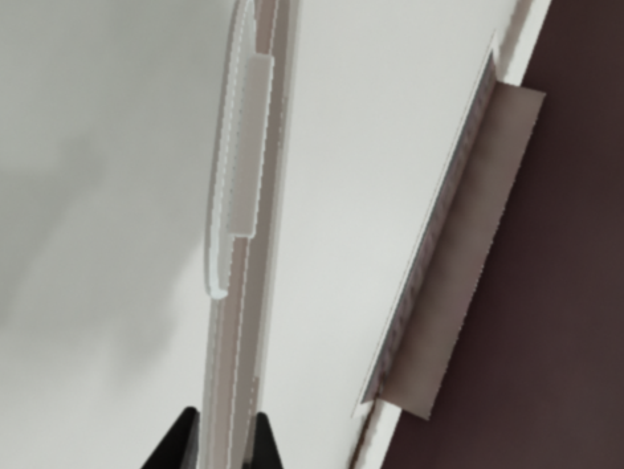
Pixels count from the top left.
farther object (the spot at column 572, row 5 | the spot at column 15, row 353) = the spot at column 572, row 5
the spot at column 604, row 54 depth estimate = 0.73 m
the spot at column 386, row 282/the spot at column 594, row 398 closer to camera = the spot at column 386, row 282
depth at the spot at column 302, row 175 = 0.32 m
camera depth of the spot at column 134, row 65 = 0.18 m
3D distance between the spot at column 302, row 175 and the spot at column 134, row 65 = 0.15 m
d(the spot at column 15, row 353, the spot at column 572, row 5) = 0.76 m
Distance (the spot at column 604, row 54, the spot at column 386, row 282) = 0.40 m
